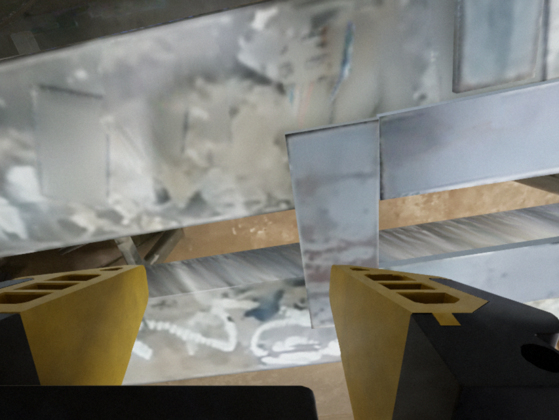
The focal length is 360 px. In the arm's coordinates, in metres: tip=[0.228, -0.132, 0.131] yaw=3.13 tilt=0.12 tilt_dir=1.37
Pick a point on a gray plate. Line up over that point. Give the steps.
Gray plate: pixel (341, 210)
Going straight down, the gripper lands at: (248, 199)
Offset right in the image ≈ 0.047 m
Offset up in the image ≈ -0.002 m
Image right, in the arm's axes = (cos(yaw), sin(yaw)) = (cos(3.13), sin(3.13)) = (-1.000, 0.012)
Image up, in the arm's axes = (-sin(yaw), cos(yaw)) = (-0.012, -1.000)
Move = offset right * image right + offset up * image up = 0.047 * (-1.000, 0.012) + (-0.002) * (-0.012, -1.000) = (-0.047, 0.003) m
Goal = tip + move = (0.228, -0.132) + (-0.047, 0.003) = (0.181, -0.129) m
Length of the move = sqrt((-0.047)^2 + 0.003^2) = 0.047 m
Lined up already (within 0.02 m)? 0.047 >= 0.02, so no
